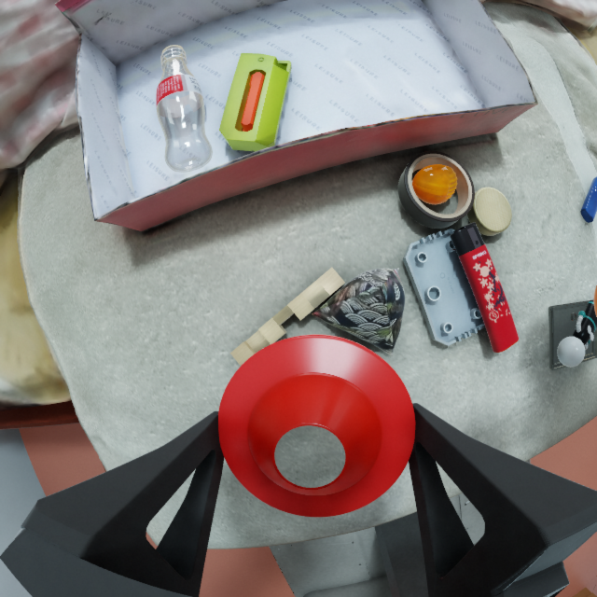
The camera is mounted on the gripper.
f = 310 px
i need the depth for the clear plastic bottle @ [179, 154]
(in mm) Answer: 160mm
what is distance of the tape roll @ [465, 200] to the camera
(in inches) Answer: 6.7in
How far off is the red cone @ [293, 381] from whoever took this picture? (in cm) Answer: 9.6cm
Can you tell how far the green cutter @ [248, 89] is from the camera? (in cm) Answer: 17.4cm
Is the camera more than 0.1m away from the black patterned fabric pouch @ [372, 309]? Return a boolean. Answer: true
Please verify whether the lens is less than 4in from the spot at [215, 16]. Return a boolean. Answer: false
